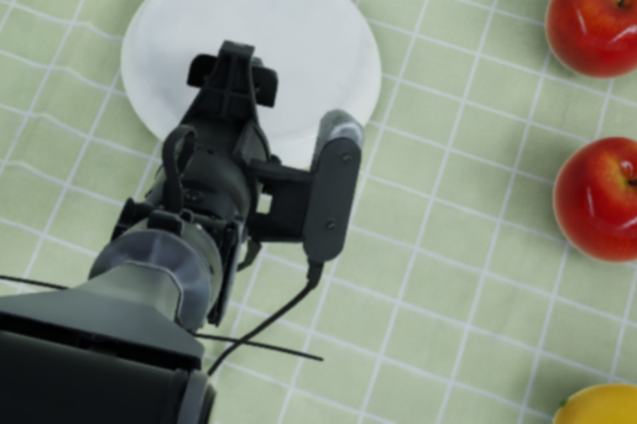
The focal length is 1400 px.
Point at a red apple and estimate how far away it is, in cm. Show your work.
Pixel: (633, 190)
Endpoints: (615, 137), (615, 263)
Size in pixels = 263 - 137 = 126 px
True size ≈ 8.0 cm
Depth = focal length · true size / size in pixels = 1400 · 8.0 / 126 = 88.9 cm
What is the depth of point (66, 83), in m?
1.00
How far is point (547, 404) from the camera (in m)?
0.89
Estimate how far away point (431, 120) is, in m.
0.98
